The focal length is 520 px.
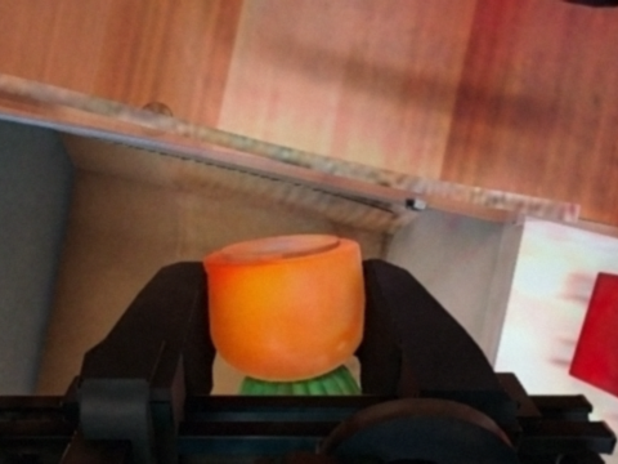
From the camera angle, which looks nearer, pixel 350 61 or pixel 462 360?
pixel 462 360

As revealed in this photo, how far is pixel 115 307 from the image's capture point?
23.7 centimetres

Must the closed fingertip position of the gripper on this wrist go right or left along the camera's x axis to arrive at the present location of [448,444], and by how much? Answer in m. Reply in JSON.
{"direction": "right", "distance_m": 0.024}

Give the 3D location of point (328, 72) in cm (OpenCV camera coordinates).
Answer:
(0.5, -4.2, 13.7)

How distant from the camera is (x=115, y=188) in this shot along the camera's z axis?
0.23 m

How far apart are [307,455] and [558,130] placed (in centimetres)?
12.0

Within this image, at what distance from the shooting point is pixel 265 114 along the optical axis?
13.5 centimetres

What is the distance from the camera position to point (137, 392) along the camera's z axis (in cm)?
7.4

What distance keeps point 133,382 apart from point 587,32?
14.7 centimetres

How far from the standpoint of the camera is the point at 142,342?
0.08 meters

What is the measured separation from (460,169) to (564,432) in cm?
7.7

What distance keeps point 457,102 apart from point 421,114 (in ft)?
0.04

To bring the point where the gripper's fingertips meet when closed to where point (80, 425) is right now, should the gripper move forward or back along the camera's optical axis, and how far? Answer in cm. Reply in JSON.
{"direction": "back", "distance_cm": 5.2}

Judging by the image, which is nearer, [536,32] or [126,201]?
[536,32]

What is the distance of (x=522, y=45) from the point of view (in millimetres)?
146

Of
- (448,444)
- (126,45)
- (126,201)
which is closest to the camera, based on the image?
(448,444)

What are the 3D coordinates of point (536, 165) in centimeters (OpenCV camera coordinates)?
(6.2, -1.8, 14.8)

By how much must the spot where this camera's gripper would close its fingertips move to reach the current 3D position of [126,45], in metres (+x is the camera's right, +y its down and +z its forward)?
(-0.040, -0.064, 0.003)

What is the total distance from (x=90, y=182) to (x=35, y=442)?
167mm

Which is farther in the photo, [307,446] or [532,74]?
[532,74]

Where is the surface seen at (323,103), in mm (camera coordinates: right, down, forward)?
(4, -34, 137)

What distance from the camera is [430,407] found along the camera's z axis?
0.07 meters

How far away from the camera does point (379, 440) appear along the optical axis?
0.225ft

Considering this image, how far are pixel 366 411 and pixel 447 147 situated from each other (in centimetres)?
9.2

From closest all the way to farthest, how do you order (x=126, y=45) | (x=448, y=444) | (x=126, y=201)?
(x=448, y=444), (x=126, y=45), (x=126, y=201)

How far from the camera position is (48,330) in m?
0.23

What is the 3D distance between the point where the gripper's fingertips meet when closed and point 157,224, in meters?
0.13
